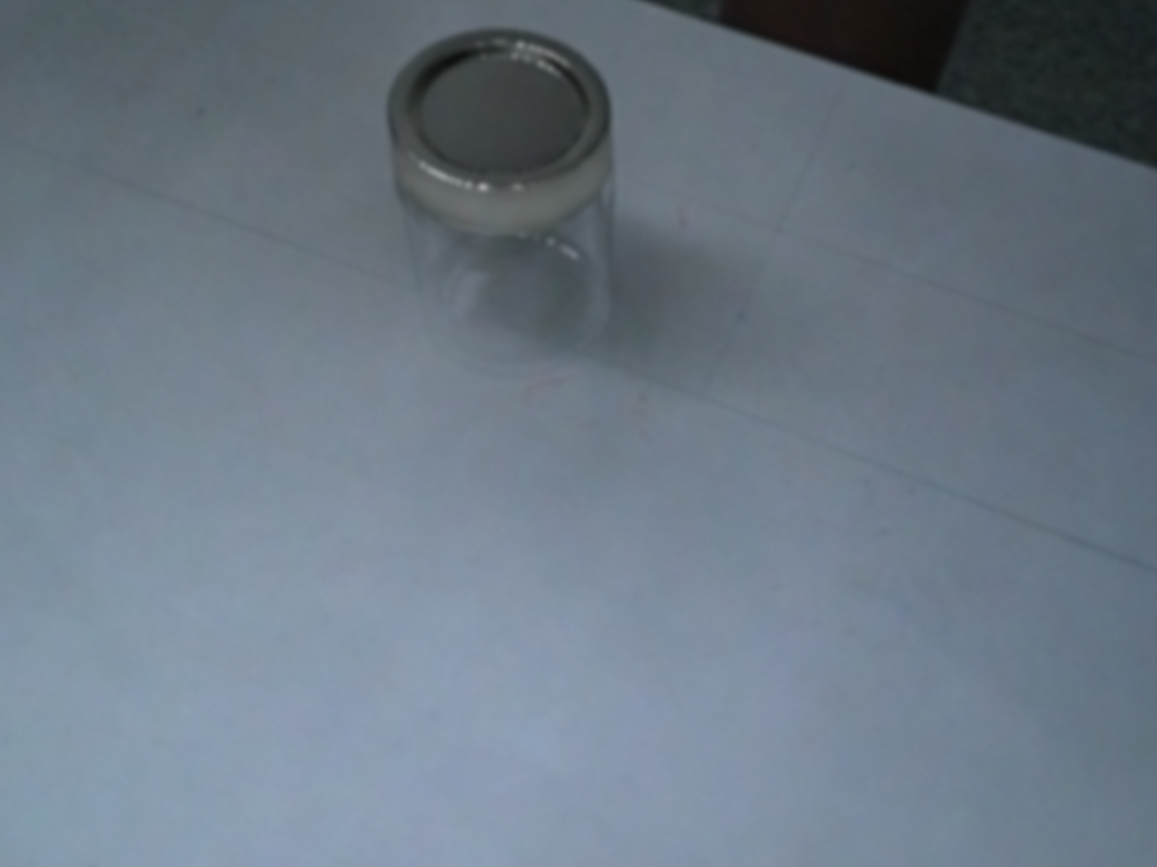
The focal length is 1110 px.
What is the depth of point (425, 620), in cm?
38.2
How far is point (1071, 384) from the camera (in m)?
0.446
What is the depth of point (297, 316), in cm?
43.7
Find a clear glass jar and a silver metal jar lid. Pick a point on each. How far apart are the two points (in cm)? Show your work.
Clear glass jar: pixel (536, 295), depth ≈ 38.2 cm
Silver metal jar lid: pixel (509, 116), depth ≈ 35.5 cm
Difference across the image ≈ 5.3 cm
Depth difference = 38.2 - 35.5 = 2.7 cm
Distance = √(difference across the image² + depth difference²) = √(5.3² + 2.7²) = 5.9 cm
